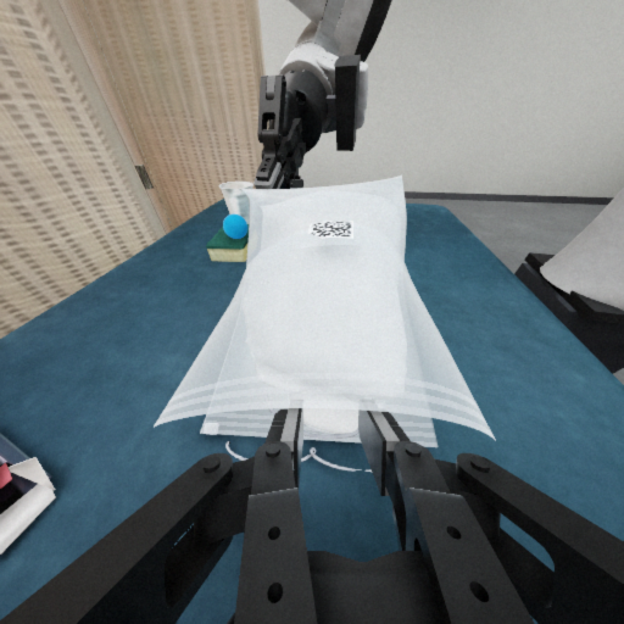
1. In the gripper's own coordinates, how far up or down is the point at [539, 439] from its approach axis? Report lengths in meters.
down by 0.06 m
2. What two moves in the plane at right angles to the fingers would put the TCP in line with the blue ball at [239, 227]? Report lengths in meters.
left by 0.14 m, up by 0.19 m
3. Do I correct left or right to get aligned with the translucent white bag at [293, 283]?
left
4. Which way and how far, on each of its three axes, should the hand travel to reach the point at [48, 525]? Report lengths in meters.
left by 0.19 m, down by 0.09 m, forward by 0.03 m
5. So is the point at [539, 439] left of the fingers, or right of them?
right
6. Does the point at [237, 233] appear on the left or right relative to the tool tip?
left
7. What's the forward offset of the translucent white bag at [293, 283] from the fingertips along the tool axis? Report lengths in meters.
0.05 m
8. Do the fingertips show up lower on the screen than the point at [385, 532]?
no
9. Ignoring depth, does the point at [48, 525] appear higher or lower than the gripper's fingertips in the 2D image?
lower
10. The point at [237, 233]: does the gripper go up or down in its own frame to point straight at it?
up
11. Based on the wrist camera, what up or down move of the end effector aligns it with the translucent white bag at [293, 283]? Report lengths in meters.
up by 0.08 m
